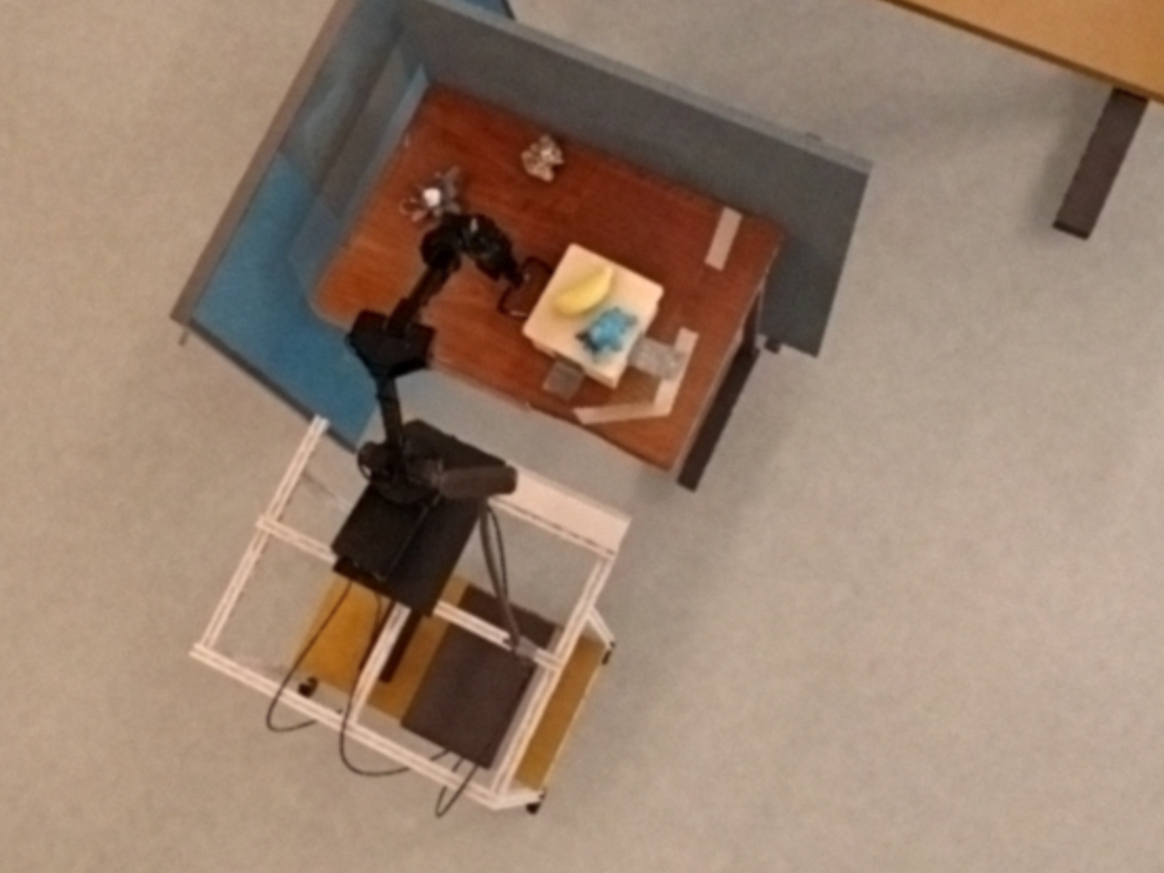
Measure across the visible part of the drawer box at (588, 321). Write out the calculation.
True size ≈ 15.3 cm
Edges: (569, 357), (619, 265)
Size in the image = sqrt((619 - 569)^2 + (357 - 265)^2) = 105 px
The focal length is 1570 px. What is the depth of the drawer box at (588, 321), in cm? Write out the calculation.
Distance from the camera = focal length * true size / size in the image = 1570 * 15.3 / 105 = 228.8 cm
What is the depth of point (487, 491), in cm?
191.7
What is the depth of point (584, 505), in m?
2.268
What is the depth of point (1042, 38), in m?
2.334
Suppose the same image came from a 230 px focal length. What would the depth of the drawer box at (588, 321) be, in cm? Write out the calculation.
Distance from the camera = focal length * true size / size in the image = 230 * 15.3 / 105 = 33.5 cm
